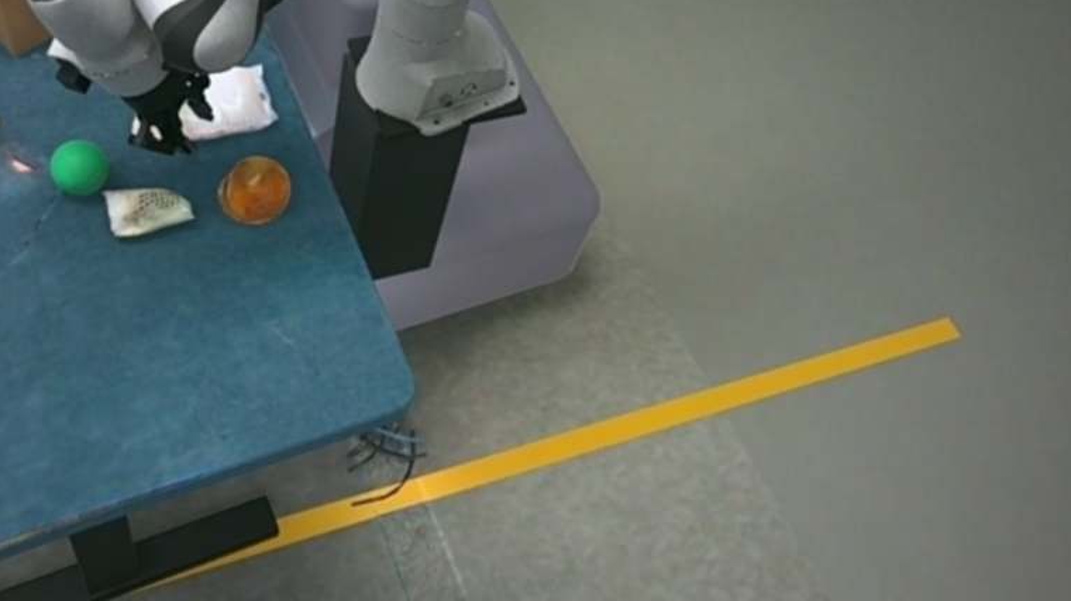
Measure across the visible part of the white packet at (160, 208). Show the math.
Real size ≈ 9.3 cm
Edge pixels: (110, 214), (190, 205)
Apparent size = √((190 − 110)² + (214 − 205)²) = 81 px
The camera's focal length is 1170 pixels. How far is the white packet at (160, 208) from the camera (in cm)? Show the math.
Depth = focal length × real size / apparent size = 1170 × 9.3 / 81 = 134.3 cm
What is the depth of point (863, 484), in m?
2.273
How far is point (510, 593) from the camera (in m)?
2.018
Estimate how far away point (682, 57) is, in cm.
278.7
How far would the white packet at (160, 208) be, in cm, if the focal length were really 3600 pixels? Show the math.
Depth = focal length × real size / apparent size = 3600 × 9.3 / 81 = 413.3 cm
